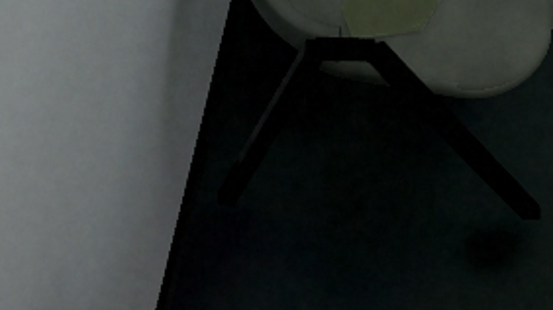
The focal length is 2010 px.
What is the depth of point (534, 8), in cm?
273.3
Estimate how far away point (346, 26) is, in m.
2.759
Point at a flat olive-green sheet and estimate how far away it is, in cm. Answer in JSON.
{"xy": [373, 16], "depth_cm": 275.0}
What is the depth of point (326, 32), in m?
2.585
